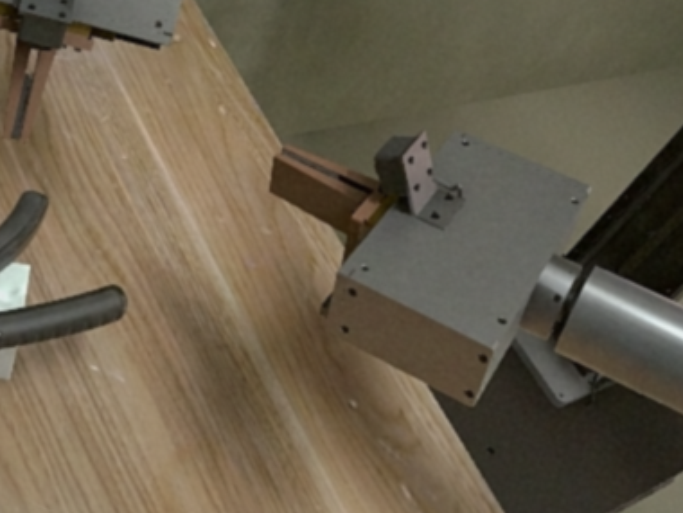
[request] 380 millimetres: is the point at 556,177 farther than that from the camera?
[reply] yep
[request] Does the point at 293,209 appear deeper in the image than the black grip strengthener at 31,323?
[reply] yep
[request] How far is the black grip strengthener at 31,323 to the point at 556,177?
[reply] 305 millimetres
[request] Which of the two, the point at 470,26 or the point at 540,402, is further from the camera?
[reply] the point at 470,26
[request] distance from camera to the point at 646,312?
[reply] 492 millimetres
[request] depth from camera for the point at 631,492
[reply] 1394 millimetres
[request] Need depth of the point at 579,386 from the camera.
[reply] 1452 millimetres
